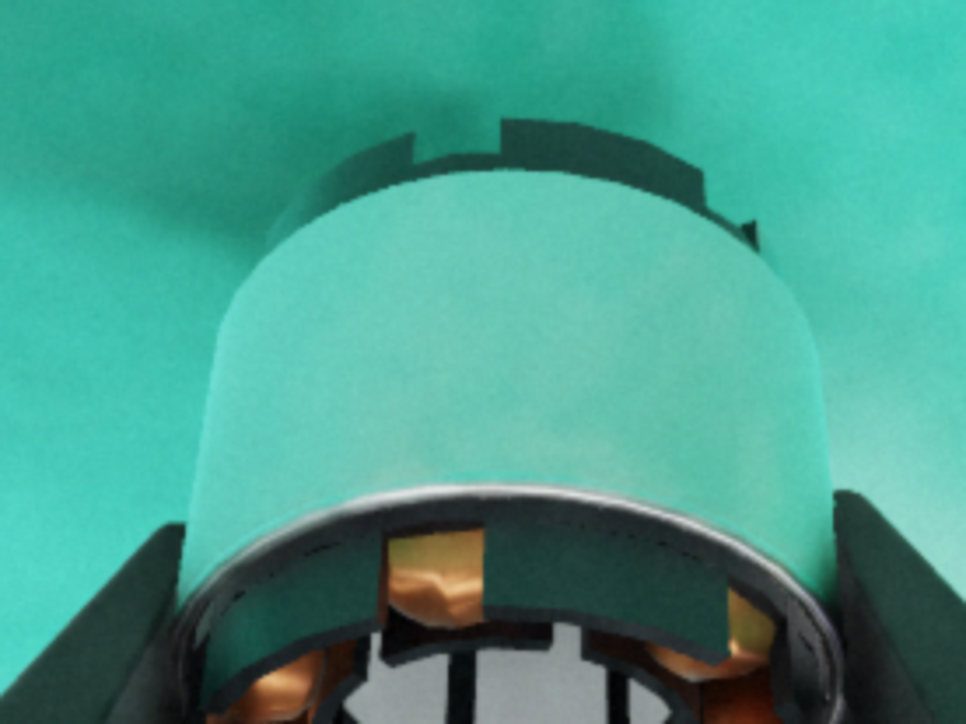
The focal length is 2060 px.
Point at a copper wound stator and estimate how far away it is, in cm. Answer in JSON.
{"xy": [379, 561], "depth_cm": 11.8}
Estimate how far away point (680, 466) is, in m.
0.122
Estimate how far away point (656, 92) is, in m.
0.167
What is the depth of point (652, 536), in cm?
12.0
